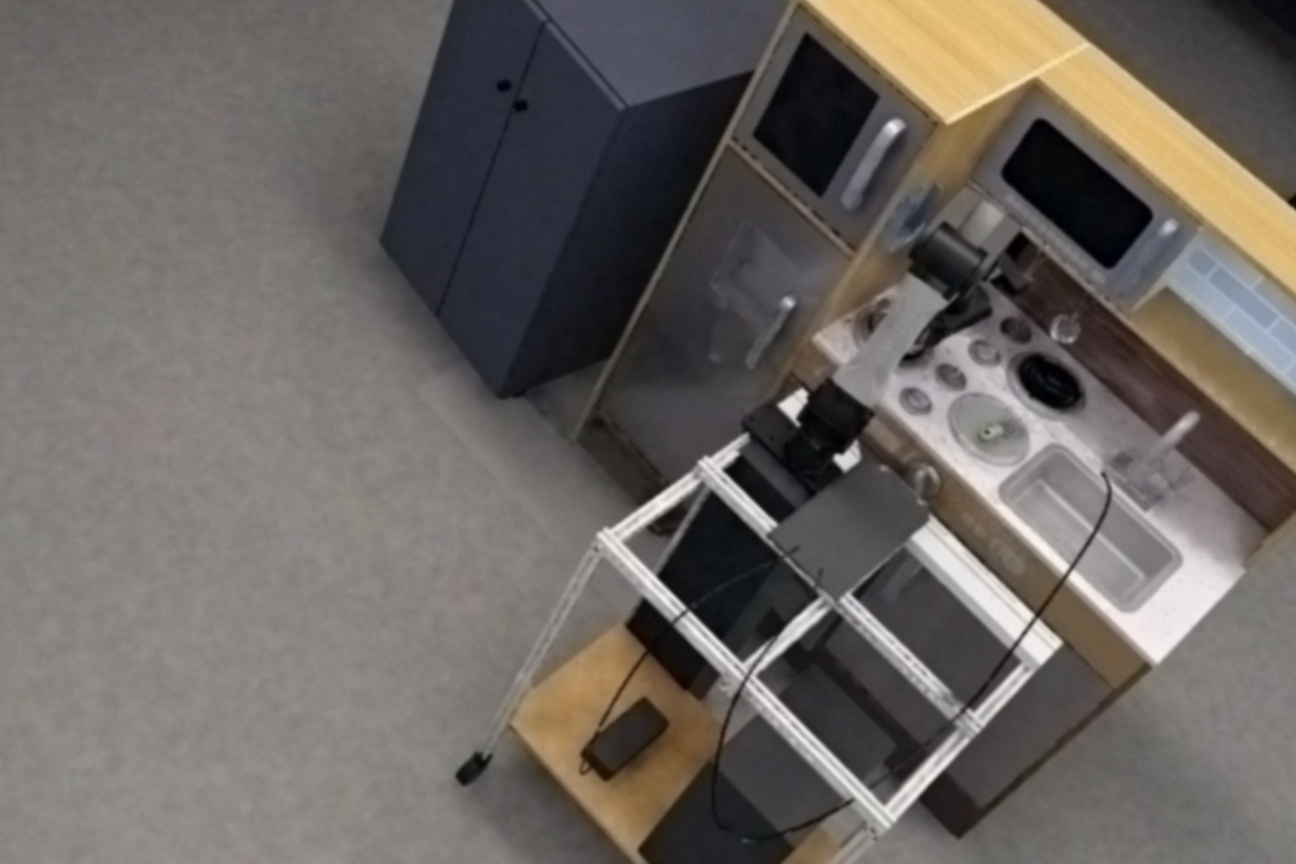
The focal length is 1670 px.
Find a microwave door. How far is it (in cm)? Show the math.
Pixel: (1132, 220)
Endpoints: (1001, 132), (1165, 270)
Apparent size = sqrt((1165 - 1001)^2 + (270 - 132)^2) = 214 px
Real size: about 31.0 cm
Distance from the camera = focal length * real size / apparent size = 1670 * 31.0 / 214 = 241.9 cm
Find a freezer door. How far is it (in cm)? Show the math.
Pixel: (847, 146)
Endpoints: (765, 71), (897, 186)
Apparent size = sqrt((897 - 765)^2 + (186 - 71)^2) = 175 px
Real size: about 26.1 cm
Distance from the camera = focal length * real size / apparent size = 1670 * 26.1 / 175 = 249.1 cm
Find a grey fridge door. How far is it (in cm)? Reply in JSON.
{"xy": [730, 263], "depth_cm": 269.2}
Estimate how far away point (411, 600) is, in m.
2.796
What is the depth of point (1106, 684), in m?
2.447
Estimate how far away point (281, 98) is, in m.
3.459
